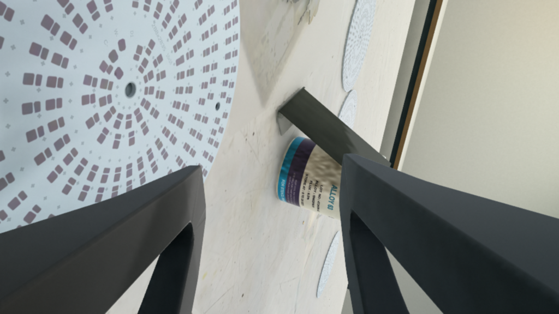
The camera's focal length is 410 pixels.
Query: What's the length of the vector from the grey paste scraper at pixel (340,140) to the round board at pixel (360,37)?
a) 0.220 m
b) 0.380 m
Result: a) 0.220 m
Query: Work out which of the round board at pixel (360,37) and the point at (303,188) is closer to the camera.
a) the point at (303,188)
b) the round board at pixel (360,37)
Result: a) the point at (303,188)
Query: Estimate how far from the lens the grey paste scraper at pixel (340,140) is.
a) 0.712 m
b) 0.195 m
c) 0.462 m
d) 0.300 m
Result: d) 0.300 m
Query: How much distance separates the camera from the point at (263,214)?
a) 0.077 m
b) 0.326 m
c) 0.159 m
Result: b) 0.326 m
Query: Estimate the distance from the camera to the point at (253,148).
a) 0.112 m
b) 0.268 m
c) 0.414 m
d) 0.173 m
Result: b) 0.268 m
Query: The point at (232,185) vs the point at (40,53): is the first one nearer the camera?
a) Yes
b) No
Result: b) No
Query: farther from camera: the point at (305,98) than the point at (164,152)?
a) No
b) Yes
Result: b) Yes
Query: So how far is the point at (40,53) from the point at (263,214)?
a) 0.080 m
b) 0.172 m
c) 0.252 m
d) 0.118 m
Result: c) 0.252 m
